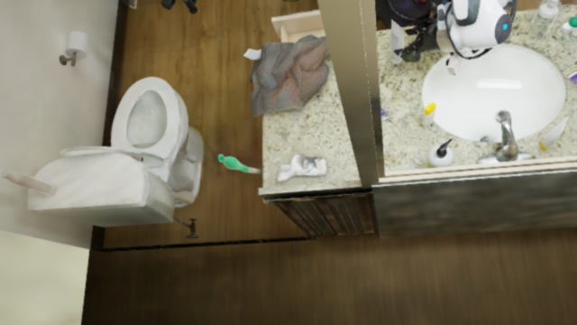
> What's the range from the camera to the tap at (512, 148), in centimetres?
126
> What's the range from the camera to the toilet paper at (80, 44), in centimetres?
227
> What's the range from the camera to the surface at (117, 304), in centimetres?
234
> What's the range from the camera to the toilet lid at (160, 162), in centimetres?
196
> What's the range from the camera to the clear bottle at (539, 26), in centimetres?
139
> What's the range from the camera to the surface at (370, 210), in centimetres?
167
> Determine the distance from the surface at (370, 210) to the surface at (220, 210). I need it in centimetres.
97
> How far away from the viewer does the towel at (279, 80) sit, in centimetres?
155
